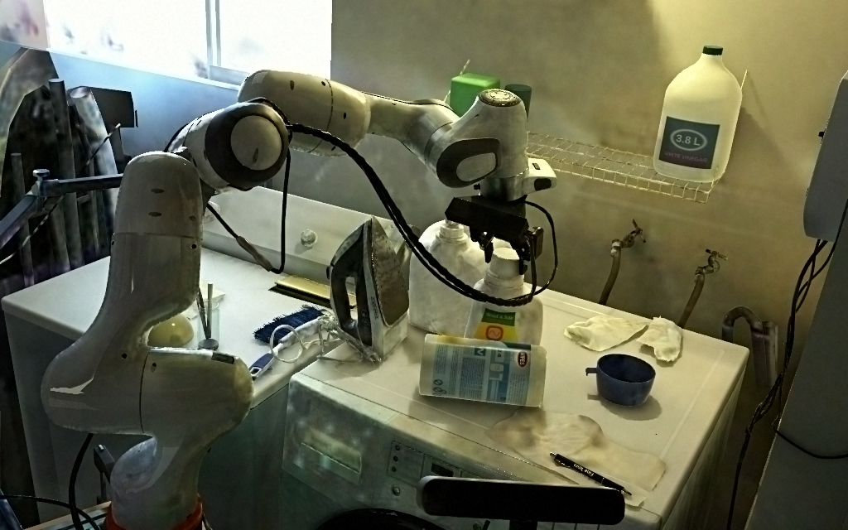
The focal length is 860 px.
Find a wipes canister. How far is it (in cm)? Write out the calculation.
Pixel: (496, 363)
Opposite edges: (420, 364), (545, 377)
Span in pixels = √((545 − 420)² + (377 − 364)²) = 126 px
Real span ≈ 21.4 cm
Depth = focal length × real span / span in pixels = 860 × 21.4 / 126 = 146.1 cm
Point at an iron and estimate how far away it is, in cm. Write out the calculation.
Pixel: (363, 251)
Opposite edges: (350, 234), (387, 355)
Span in pixels = √((387 − 350)² + (355 − 234)²) = 127 px
Real span ≈ 24.2 cm
Depth = focal length × real span / span in pixels = 860 × 24.2 / 127 = 163.9 cm
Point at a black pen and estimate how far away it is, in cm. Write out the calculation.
Pixel: (602, 480)
Opposite edges: (549, 455), (631, 495)
Span in pixels = √((631 − 549)² + (495 − 455)²) = 91 px
Real span ≈ 14.3 cm
Depth = focal length × real span / span in pixels = 860 × 14.3 / 91 = 135.1 cm
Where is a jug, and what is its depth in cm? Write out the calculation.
Pixel: (703, 127)
Opposite edges: (686, 180), (713, 45)
Span in pixels = √((713 − 686)² + (180 − 45)²) = 138 px
Real span ≈ 28.6 cm
Depth = focal length × real span / span in pixels = 860 × 28.6 / 138 = 178.2 cm
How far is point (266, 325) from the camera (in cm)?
183.2
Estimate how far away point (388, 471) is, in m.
1.437
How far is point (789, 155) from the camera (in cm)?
188.8
